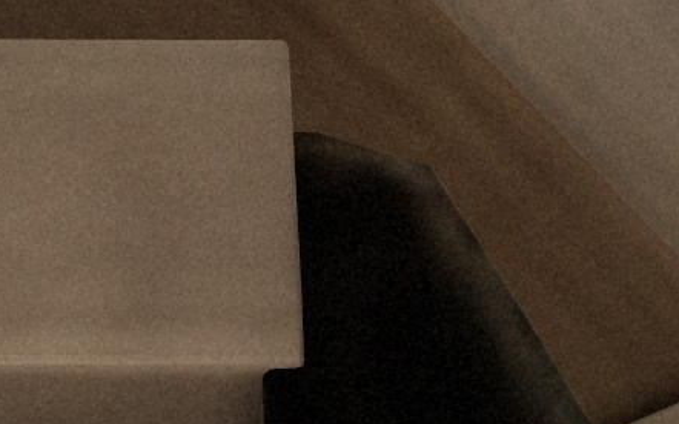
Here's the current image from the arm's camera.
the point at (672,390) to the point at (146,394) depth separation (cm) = 13.6
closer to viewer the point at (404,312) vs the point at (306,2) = point at (404,312)
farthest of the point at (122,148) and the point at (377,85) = point at (377,85)
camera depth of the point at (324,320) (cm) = 6.1
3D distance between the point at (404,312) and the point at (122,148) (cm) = 1.9
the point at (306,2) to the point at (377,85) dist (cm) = 1.4
